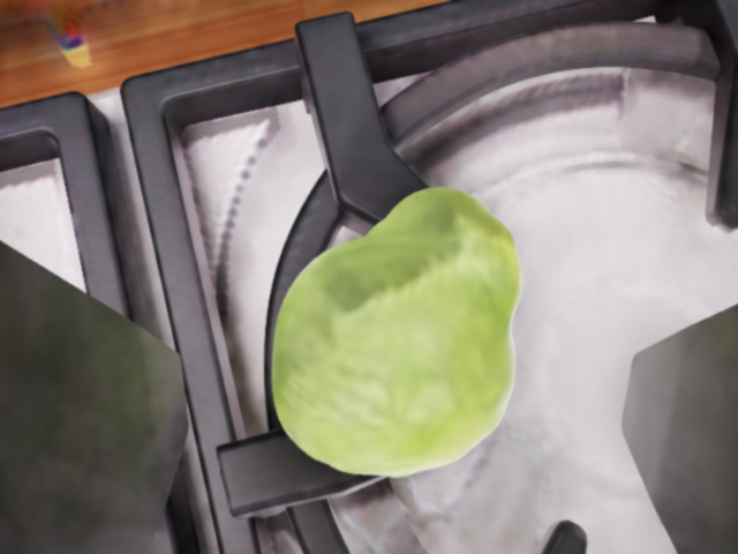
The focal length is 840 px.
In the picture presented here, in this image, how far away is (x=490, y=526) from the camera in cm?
12.7

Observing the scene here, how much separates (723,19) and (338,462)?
9.1cm

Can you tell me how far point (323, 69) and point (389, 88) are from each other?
23 millimetres

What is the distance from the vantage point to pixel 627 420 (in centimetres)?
10.5

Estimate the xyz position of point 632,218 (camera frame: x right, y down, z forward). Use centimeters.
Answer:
(4.3, -1.0, 13.7)

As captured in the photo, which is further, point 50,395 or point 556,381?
point 556,381

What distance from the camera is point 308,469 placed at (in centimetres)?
11.6

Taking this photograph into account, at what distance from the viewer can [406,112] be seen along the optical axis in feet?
0.435

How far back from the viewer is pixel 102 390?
0.075 m

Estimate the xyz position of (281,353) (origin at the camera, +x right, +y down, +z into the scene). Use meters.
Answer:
(-0.010, 0.009, 0.096)

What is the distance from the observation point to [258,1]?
0.165 meters

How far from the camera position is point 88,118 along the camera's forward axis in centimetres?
13.7

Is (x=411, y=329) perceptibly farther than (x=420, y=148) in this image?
No

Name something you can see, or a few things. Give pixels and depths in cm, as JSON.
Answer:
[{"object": "green vegetable", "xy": [405, 390], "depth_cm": 9.0}]

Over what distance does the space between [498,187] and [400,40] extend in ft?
0.097

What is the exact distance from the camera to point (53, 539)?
0.215 feet

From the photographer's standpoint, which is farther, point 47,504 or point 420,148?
point 420,148

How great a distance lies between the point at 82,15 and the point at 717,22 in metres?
0.117
